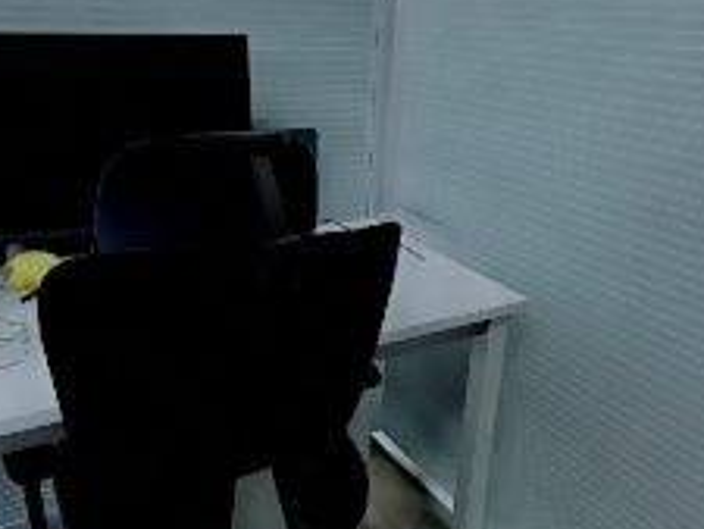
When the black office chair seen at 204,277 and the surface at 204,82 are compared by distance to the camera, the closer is the black office chair seen at 204,277.
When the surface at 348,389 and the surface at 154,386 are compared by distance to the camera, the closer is the surface at 154,386.
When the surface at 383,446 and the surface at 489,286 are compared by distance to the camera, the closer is the surface at 489,286.
